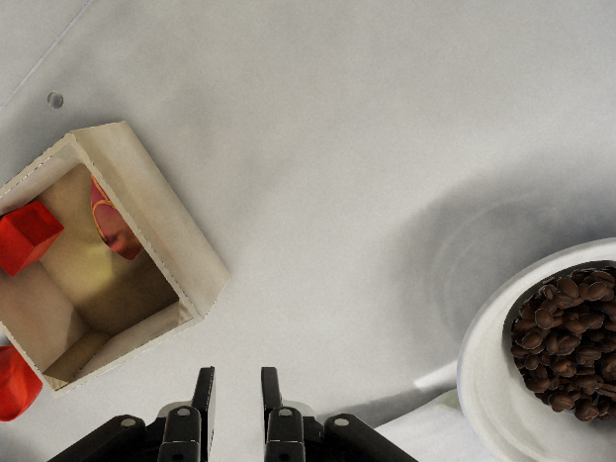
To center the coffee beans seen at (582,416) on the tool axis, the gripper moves 20.1 centimeters right and 4.6 centimeters down.
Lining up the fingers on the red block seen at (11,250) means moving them 15.8 centimeters left and 4.2 centimeters up.
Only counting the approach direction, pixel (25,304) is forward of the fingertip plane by 11.6 centimeters.
